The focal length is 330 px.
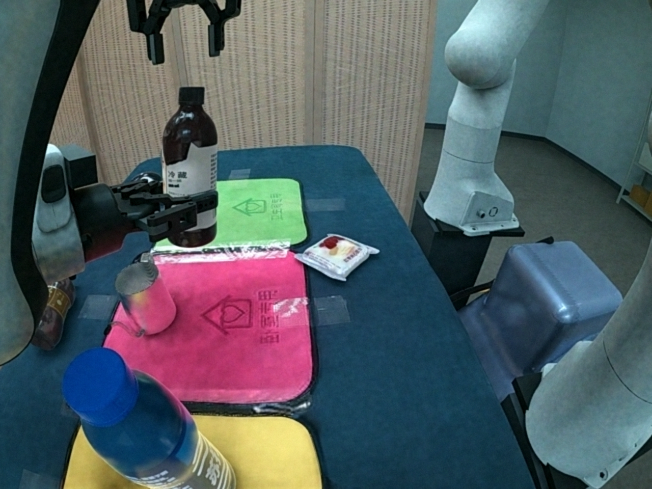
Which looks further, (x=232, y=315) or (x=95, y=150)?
(x=95, y=150)

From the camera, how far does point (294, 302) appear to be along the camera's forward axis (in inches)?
17.92

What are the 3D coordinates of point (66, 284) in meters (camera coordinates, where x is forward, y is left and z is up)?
(0.392, 0.404, -0.063)

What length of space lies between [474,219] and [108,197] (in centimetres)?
62.1

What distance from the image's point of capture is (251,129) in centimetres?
124.6

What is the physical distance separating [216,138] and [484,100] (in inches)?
19.21

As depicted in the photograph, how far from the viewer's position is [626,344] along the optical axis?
0.180 m

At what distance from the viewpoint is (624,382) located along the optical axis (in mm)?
175

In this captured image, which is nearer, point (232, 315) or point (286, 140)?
point (232, 315)

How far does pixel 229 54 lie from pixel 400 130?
2.524 feet

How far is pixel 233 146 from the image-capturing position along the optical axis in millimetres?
1293

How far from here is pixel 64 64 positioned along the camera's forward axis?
0.080 m

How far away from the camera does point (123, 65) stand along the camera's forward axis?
102.6 centimetres

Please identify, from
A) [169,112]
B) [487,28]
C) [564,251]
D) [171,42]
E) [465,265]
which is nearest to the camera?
[487,28]

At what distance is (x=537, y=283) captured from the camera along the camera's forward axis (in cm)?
46.8

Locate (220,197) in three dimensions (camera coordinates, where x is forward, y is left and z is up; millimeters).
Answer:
(710, 241, 107)

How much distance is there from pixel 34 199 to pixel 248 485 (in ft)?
0.970
